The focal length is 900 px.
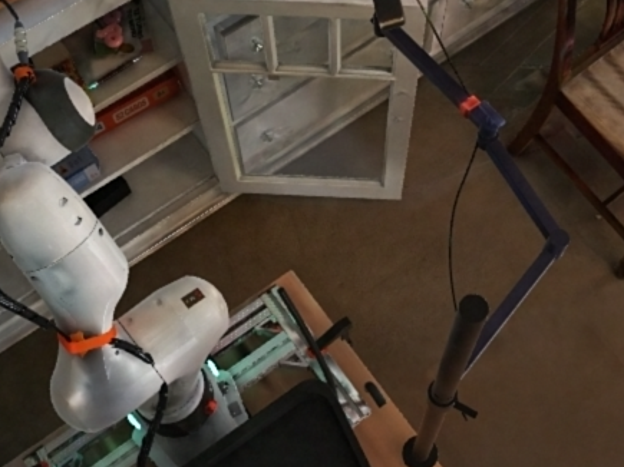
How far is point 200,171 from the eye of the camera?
2.520 m

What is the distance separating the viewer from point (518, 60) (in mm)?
2778

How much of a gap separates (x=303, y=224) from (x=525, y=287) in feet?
4.764

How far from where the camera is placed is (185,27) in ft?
5.873

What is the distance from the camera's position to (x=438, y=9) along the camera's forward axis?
8.306 feet

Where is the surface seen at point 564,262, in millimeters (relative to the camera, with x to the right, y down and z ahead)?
(710, 83, 2508)

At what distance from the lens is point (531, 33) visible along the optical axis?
9.246ft

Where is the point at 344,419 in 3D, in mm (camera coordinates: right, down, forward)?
(48, 268, 1315)

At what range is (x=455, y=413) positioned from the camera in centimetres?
235.1

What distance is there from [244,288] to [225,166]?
0.359m

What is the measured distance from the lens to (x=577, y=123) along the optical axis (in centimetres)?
225.6

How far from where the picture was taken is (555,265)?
8.219 ft

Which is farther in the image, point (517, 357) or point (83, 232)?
point (517, 357)

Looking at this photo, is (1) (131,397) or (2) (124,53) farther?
(2) (124,53)

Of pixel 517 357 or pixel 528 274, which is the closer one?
pixel 528 274

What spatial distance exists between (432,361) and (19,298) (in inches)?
43.29

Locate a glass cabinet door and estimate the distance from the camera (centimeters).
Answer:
(268, 119), 214.1 centimeters

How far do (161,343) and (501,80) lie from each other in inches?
73.47
